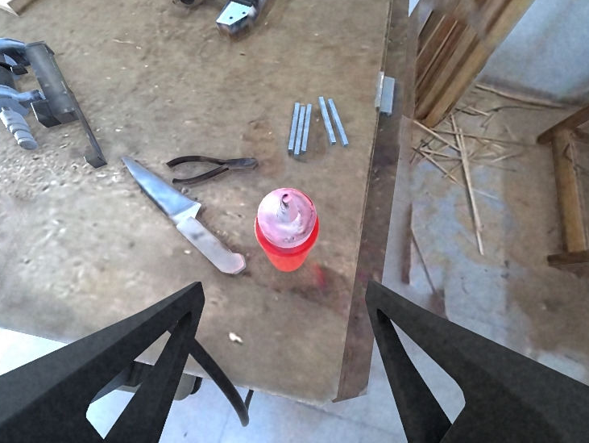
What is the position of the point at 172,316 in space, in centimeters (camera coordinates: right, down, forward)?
(-4.8, 3.8, 8.2)

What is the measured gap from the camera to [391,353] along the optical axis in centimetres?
8.8

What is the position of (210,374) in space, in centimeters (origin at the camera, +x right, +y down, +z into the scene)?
(-9.4, 17.4, 23.0)

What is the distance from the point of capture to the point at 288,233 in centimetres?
14.5

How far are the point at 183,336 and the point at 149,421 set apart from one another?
0.03 m

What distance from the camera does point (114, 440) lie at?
6.9 cm

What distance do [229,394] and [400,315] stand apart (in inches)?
10.58

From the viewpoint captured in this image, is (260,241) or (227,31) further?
(227,31)

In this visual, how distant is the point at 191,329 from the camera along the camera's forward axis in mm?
96

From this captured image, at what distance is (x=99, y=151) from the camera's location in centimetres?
36.5

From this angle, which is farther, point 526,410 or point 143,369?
point 143,369

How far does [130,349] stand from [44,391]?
21mm

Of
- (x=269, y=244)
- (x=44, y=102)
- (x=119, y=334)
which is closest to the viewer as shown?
(x=119, y=334)

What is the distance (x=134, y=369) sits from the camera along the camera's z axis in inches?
29.30

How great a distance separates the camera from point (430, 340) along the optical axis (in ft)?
0.21

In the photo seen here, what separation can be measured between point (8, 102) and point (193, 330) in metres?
0.58

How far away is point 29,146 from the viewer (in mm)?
352
